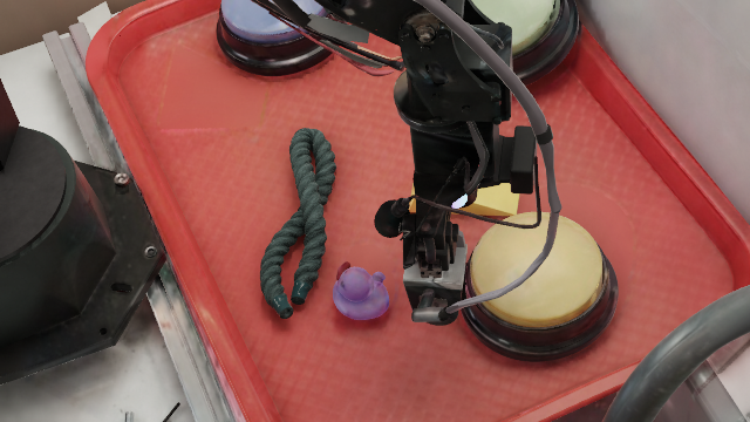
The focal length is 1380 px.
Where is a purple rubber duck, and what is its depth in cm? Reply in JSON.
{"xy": [365, 288], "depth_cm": 75.9}
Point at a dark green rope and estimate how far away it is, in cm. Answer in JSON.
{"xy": [306, 274], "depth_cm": 79.1}
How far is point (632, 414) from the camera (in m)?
0.611
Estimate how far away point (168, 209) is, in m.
0.828
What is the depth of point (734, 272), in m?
0.774
